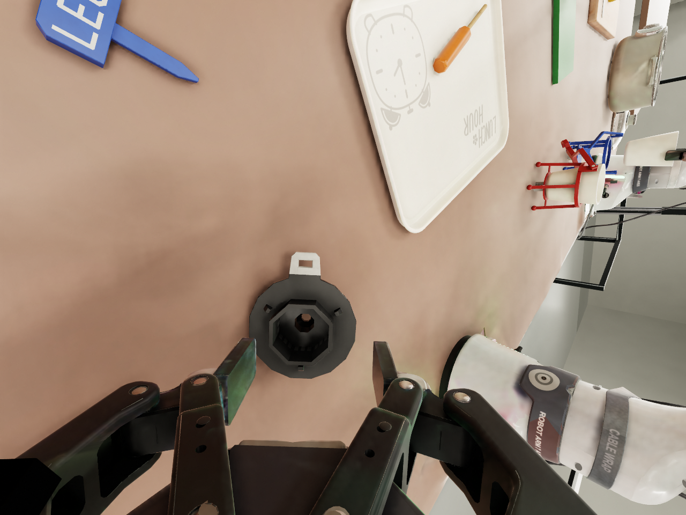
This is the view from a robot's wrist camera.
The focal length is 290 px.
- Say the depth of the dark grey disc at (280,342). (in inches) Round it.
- Roughly 9 inches.
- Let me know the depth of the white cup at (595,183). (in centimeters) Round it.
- Roughly 54 centimeters.
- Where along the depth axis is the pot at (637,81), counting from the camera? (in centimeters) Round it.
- Roughly 101 centimeters.
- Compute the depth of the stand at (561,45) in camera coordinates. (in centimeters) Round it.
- Roughly 60 centimeters.
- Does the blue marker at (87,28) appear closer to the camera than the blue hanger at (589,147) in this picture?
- Yes.
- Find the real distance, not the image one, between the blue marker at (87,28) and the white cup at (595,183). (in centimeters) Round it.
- Roughly 71 centimeters.
